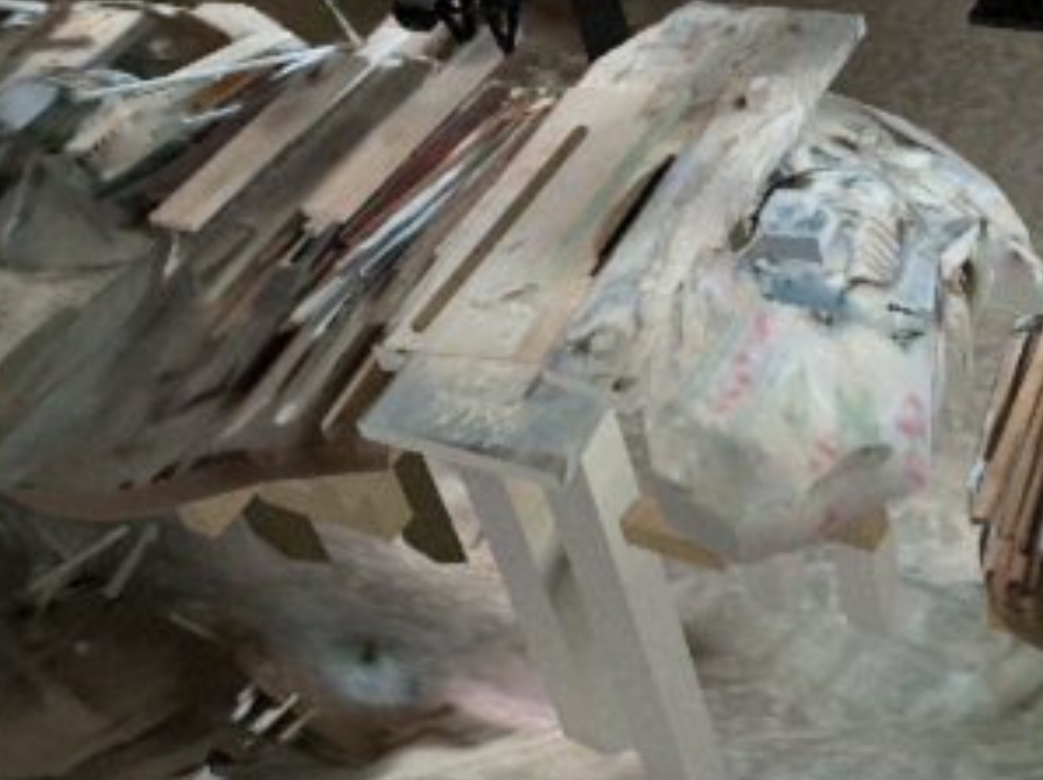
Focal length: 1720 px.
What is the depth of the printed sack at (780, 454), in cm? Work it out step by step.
Real size ≈ 24.0 cm
Edge pixels: (741, 566), (830, 315)
Size in pixels = sqrt((830 - 741)^2 + (566 - 315)^2) = 266 px
Depth = focal length * real size / size in pixels = 1720 * 24.0 / 266 = 155.2 cm
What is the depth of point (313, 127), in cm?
200.4
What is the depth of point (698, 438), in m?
1.474
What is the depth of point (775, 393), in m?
1.488
